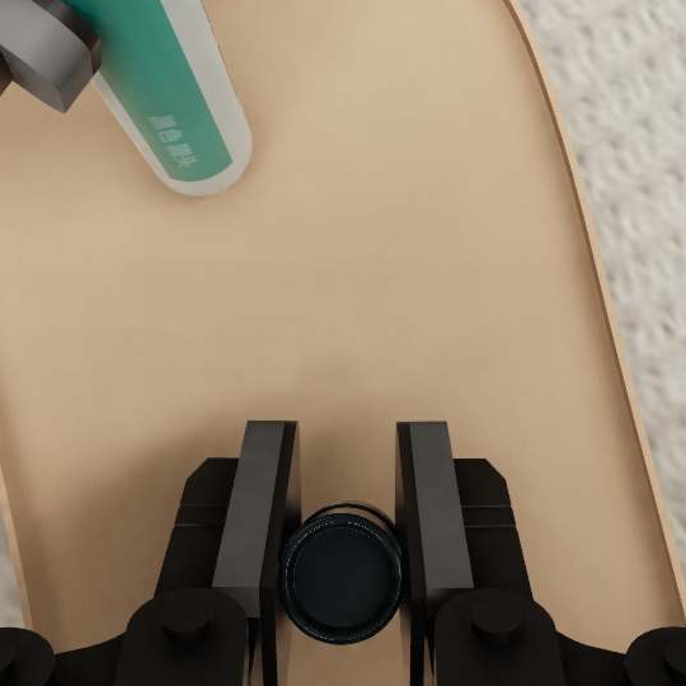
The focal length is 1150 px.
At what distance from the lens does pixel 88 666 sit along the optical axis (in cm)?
12.0

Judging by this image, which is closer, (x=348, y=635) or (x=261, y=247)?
(x=348, y=635)

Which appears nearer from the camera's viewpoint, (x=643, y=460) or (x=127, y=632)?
(x=127, y=632)

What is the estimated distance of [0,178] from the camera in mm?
189

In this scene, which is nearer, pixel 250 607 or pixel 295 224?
pixel 250 607

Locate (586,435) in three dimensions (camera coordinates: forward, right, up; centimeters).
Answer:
(18.0, 3.8, -1.4)

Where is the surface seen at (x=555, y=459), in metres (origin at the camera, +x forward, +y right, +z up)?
(0.180, 0.033, -0.018)

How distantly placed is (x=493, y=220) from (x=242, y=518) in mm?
74

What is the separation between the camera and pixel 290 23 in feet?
0.629

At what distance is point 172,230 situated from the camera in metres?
0.187

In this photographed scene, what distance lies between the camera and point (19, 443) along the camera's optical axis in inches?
7.18

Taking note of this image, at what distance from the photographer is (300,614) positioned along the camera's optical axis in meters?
0.128

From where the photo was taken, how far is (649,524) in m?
0.178

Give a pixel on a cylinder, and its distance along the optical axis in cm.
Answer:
(347, 553), 13.1 cm

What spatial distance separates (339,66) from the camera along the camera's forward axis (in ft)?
0.624

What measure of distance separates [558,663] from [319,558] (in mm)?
30

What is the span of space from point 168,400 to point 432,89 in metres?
0.067
